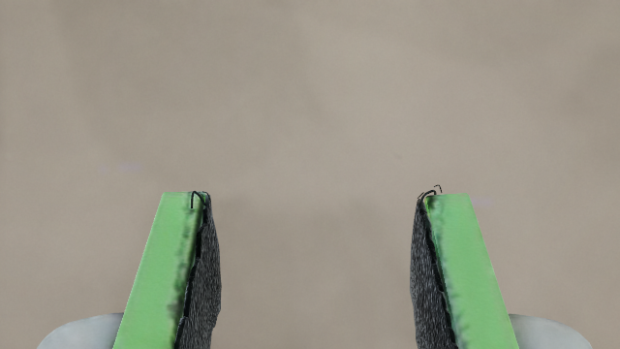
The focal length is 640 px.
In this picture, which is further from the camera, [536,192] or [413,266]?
[536,192]

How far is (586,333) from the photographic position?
225mm

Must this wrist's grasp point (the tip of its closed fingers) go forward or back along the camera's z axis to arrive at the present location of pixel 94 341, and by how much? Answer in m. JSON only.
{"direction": "back", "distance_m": 0.031}

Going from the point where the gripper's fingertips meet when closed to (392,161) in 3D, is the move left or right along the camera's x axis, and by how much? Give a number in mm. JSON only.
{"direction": "right", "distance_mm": 29}

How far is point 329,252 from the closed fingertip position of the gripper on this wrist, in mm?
112

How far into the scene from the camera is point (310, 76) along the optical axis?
23.1 centimetres

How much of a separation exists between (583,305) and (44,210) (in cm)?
19.4

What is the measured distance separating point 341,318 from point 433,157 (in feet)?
0.216

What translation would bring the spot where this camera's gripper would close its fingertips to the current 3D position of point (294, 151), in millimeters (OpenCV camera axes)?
(-6, -19, 113)

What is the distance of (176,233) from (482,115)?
0.158 metres

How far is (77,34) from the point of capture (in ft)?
0.763

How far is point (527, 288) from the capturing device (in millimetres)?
226

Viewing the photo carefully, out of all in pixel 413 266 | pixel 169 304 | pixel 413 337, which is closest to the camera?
pixel 169 304

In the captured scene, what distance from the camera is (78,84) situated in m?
0.231

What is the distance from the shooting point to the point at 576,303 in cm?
22.6

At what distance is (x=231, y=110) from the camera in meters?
0.231

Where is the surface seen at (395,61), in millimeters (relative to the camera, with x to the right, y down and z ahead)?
(31, -41, 231)

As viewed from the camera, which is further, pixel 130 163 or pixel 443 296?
pixel 130 163

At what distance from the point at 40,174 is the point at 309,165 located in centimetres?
9.6

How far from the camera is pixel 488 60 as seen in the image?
23.1 centimetres

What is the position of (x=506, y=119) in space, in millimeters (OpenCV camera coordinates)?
(70, -20, 230)

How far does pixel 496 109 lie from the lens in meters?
0.230

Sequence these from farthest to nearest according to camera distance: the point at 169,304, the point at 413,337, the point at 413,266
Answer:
the point at 413,337, the point at 413,266, the point at 169,304

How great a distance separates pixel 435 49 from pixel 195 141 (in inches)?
3.65

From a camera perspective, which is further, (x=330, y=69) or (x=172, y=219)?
(x=330, y=69)

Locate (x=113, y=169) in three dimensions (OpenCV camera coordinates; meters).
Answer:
(-0.070, -0.002, 0.229)

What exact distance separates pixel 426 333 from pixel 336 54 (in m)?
0.151
